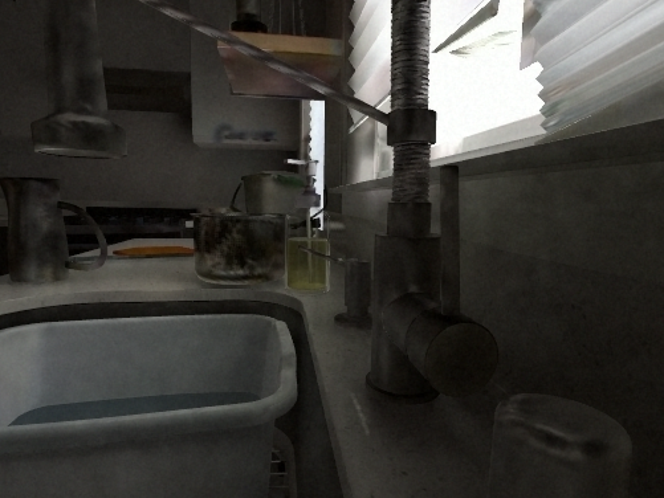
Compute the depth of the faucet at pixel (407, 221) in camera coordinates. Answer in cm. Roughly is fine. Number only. 28
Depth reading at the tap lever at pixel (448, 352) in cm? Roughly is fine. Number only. 22
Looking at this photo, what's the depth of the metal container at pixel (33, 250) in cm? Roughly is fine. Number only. 65
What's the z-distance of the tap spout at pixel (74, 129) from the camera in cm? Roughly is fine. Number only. 24
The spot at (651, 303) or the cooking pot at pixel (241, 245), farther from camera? cooking pot at pixel (241, 245)
